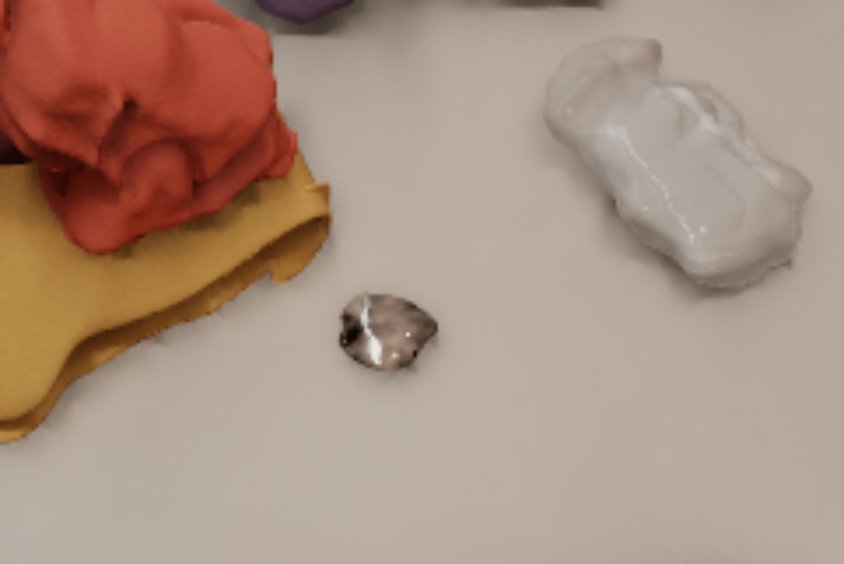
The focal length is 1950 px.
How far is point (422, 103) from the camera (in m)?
1.11
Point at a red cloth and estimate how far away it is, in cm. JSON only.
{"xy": [148, 82], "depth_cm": 93.4}
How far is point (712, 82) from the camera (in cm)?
115.7
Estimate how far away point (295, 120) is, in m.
1.08
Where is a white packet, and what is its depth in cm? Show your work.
Pixel: (688, 145)
Endpoints: (565, 56), (779, 262)
Apparent size = sqrt((779 - 565)**2 + (262 - 56)**2) = 297 px
Actual size ~ 17.0 cm
Depth = focal length * actual size / apparent size = 1950 * 17.0 / 297 = 111.6 cm
